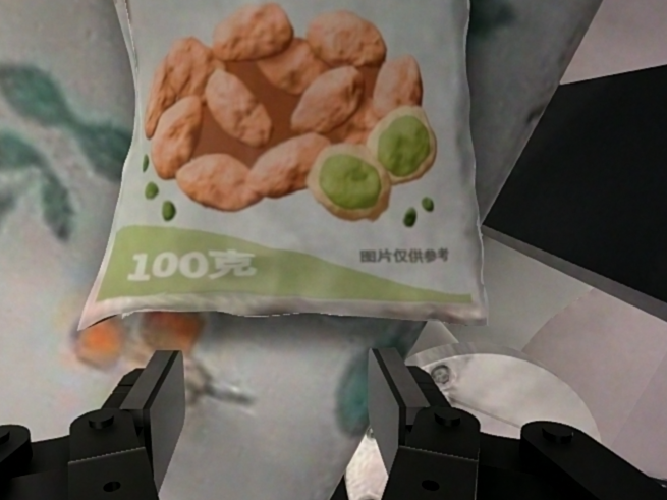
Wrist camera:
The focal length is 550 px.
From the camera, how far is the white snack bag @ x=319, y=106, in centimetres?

12.2

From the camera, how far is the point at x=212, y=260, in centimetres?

12.9

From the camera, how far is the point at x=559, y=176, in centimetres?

43.1

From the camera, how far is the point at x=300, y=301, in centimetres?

13.4

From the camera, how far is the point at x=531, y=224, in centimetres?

43.4

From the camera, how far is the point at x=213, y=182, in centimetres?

12.3

